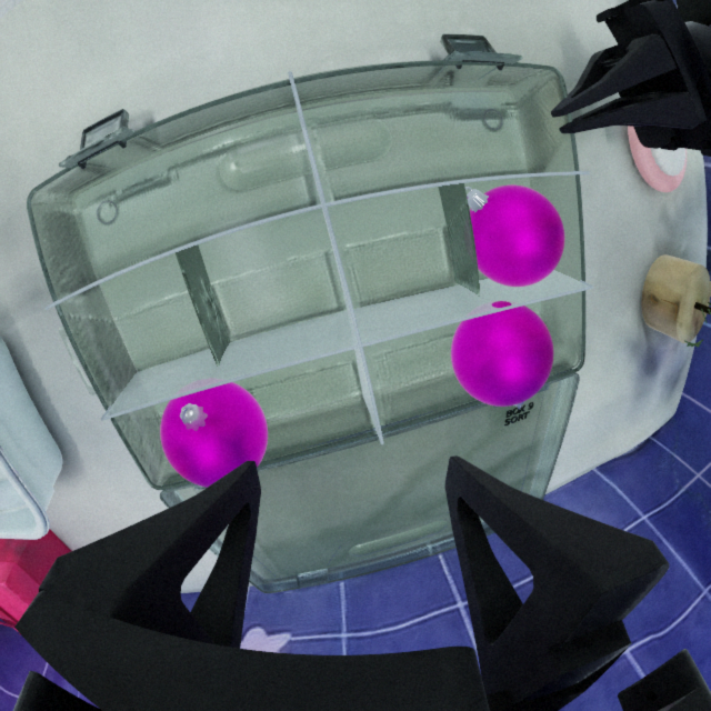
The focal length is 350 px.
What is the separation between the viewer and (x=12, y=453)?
5.81 inches

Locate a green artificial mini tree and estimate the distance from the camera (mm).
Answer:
(662,300), 223 mm

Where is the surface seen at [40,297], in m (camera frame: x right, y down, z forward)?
(-0.211, -0.039, 0.165)

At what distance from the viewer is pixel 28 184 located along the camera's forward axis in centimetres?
13.6

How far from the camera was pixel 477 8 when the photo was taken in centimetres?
14.1

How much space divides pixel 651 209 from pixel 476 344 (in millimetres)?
250

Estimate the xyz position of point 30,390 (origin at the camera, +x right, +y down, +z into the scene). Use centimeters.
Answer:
(-24.9, 2.7, 18.6)

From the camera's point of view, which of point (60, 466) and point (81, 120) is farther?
point (60, 466)

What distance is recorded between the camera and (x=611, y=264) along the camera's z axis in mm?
230

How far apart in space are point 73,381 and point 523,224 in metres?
0.295

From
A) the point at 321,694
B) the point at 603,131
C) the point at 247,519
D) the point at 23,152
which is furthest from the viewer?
the point at 603,131

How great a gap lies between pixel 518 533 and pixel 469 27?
267mm

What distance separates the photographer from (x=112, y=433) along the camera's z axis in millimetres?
211

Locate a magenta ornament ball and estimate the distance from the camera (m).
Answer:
(500, 346), 0.156 m

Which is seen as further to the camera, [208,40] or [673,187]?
[673,187]

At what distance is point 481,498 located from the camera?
8.3 cm

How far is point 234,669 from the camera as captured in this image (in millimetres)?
30

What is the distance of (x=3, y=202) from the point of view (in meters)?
0.134

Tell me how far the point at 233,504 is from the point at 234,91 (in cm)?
20.0
